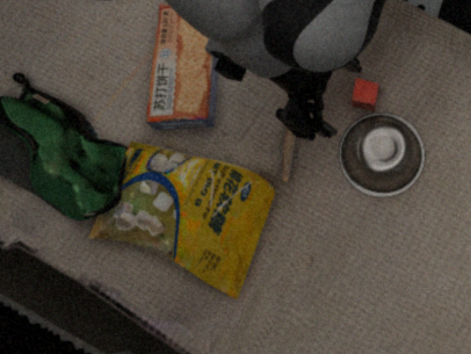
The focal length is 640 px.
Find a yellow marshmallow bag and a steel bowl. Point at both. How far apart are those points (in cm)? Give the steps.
Yellow marshmallow bag: at (171, 201), depth: about 92.2 cm
Steel bowl: at (376, 139), depth: about 94.5 cm
Difference across the image: about 31.0 cm
Depth difference = 94.5 - 92.2 = 2.3 cm
Total distance = sqrt(difference across the image^2 + depth difference^2) = sqrt(31.0^2 + 2.3^2) = 31.1 cm
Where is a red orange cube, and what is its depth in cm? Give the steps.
Position in the image: (368, 101)
Opposite edges: (362, 109), (369, 81)
Apparent size = sqrt((369 - 362)^2 + (109 - 81)^2) = 29 px
Actual size: about 4.5 cm
Depth = focal length * actual size / apparent size = 640 * 4.5 / 29 = 99.3 cm
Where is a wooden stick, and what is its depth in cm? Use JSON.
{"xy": [288, 142], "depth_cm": 97.9}
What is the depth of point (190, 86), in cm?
97.5
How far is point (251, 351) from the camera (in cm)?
90.6
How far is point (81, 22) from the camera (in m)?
1.068
